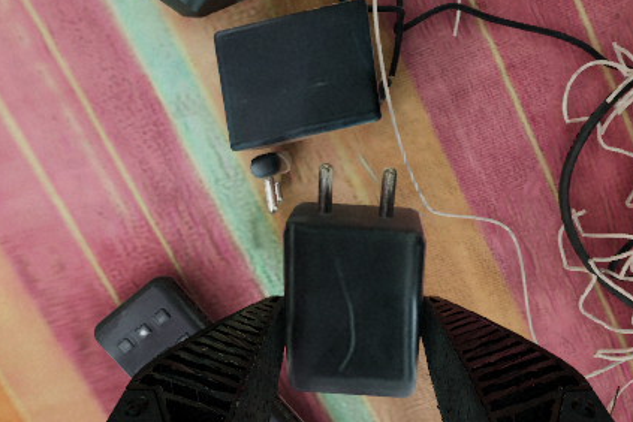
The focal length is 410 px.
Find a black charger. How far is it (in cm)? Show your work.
Pixel: (368, 338)
Endpoints: (344, 395), (356, 205)
Size in pixels = sqrt((356 - 344)^2 + (395 - 205)^2) = 190 px
Actual size ≈ 5.7 cm
Depth = focal length * actual size / size in pixels = 410 * 5.7 / 190 = 12.3 cm
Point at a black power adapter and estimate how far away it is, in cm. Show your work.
Pixel: (310, 60)
Endpoints: (221, 94), (373, 58)
Size in pixels = sqrt((373 - 221)^2 + (94 - 58)^2) = 156 px
Actual size ≈ 5.9 cm
Depth = focal length * actual size / size in pixels = 410 * 5.9 / 156 = 15.5 cm
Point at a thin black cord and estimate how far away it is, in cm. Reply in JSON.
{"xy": [412, 23], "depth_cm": 18.6}
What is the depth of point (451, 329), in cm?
11.0
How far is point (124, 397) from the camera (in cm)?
8.5
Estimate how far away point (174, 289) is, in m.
0.19
